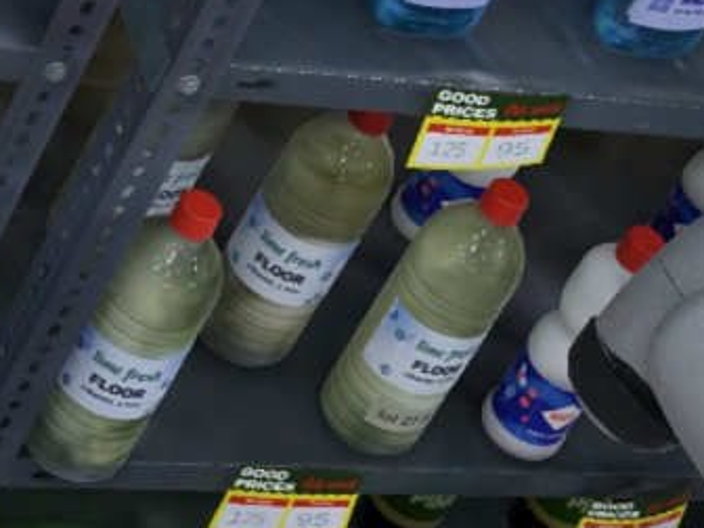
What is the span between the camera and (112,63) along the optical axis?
270.2 cm

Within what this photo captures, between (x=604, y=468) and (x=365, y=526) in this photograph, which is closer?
(x=604, y=468)

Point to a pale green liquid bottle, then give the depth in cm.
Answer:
(374, 371), 248.9 cm

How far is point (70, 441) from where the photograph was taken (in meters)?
2.364

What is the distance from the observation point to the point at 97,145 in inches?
87.11

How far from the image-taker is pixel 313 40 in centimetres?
220.3

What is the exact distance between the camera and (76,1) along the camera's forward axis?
2.063 m

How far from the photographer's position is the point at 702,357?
7.102 ft

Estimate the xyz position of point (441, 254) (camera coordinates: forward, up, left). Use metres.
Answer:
(2.418, 0.007, -0.062)

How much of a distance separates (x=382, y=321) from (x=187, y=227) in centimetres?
25.6

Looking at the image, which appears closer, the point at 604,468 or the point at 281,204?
the point at 281,204

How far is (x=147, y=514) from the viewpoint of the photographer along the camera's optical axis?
2956 millimetres

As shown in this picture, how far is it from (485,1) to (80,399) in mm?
385

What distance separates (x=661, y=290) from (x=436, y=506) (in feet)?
2.500

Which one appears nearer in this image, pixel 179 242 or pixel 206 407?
pixel 179 242

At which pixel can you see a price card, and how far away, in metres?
[248,501], 2.497 metres

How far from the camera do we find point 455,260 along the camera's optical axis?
2414mm

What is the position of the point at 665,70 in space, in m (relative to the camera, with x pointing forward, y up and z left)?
(2.341, 0.130, -0.211)

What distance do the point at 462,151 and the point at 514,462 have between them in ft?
1.328
